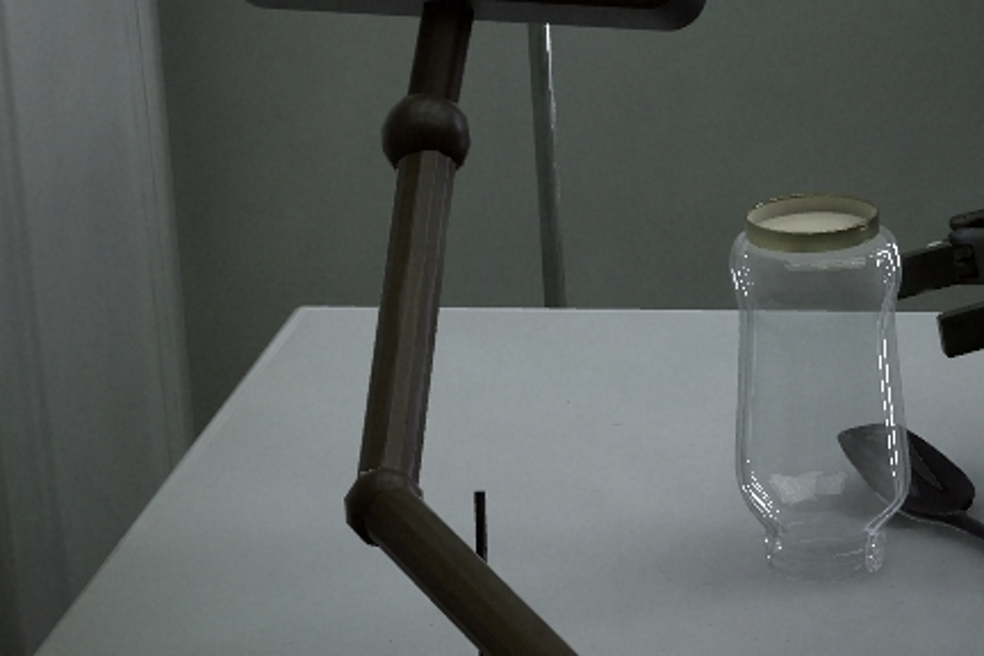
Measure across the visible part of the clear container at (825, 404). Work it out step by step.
Physical size ≈ 8.1 cm
Edges: (738, 408), (904, 402)
Size in the image = √((904 − 738)² + (408 − 402)²) = 166 px
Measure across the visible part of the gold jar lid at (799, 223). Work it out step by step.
Physical size ≈ 6.4 cm
Edges: (745, 223), (878, 223)
Size in the image = 878 − 745 = 133 px
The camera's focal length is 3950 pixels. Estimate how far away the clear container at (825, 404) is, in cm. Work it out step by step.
Distance = focal length × physical size / size in the image = 3950 × 8.1 / 166 = 192.7 cm
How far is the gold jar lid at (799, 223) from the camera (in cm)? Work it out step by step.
Distance = focal length × physical size / size in the image = 3950 × 6.4 / 133 = 190.1 cm
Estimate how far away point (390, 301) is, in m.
1.285
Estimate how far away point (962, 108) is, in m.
2.705
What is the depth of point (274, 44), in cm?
278.6
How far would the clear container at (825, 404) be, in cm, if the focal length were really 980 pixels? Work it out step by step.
Distance = focal length × physical size / size in the image = 980 × 8.1 / 166 = 47.8 cm
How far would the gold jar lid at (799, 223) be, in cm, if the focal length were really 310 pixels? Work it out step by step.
Distance = focal length × physical size / size in the image = 310 × 6.4 / 133 = 14.9 cm
